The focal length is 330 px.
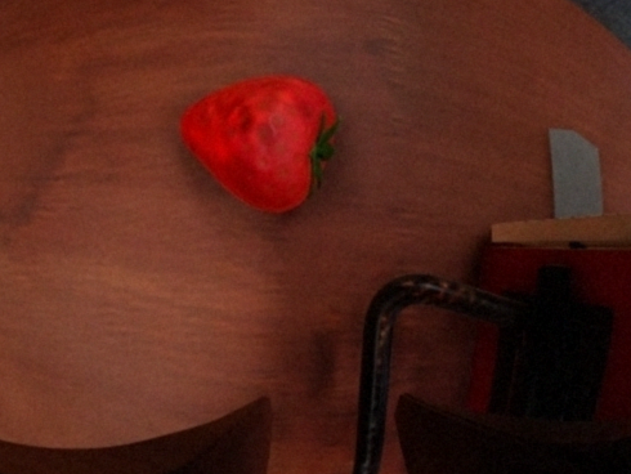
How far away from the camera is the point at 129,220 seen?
0.104 m

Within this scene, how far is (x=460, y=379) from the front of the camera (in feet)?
0.412

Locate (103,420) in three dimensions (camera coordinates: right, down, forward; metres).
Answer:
(-0.084, 0.073, 0.099)

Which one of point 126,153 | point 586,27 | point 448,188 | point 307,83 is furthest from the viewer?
point 586,27

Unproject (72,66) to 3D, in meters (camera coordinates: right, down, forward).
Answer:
(-0.100, -0.071, 0.099)

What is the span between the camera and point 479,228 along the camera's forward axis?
0.128m

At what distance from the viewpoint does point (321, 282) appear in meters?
0.116

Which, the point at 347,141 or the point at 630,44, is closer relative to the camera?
the point at 347,141

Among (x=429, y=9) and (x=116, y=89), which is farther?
(x=429, y=9)

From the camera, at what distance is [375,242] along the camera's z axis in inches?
4.70

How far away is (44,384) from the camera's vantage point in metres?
0.094

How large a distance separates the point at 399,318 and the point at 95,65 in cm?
15.8

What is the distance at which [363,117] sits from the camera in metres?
0.120

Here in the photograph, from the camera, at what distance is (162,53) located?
107mm

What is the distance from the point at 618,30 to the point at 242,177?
0.333 metres

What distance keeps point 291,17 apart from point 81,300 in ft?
0.451

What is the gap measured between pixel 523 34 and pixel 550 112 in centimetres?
4.9
